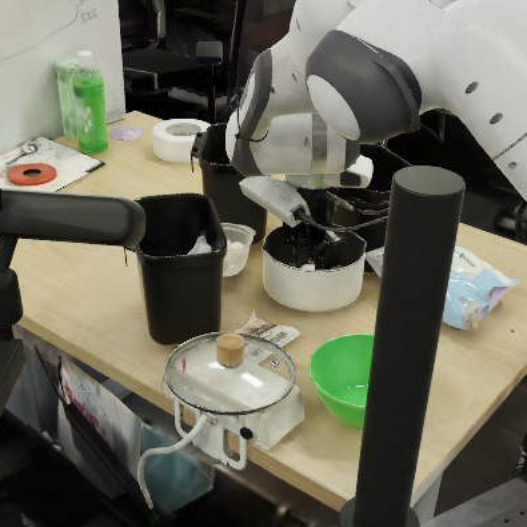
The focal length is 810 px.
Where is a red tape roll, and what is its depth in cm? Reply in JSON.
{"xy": [47, 176], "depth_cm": 162.0}
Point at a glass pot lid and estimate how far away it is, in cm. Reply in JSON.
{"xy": [222, 368], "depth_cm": 101.4}
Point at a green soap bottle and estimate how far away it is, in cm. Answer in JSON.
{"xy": [84, 94], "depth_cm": 167.8}
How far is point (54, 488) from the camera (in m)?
1.943
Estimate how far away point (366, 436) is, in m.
0.393
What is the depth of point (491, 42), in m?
0.585
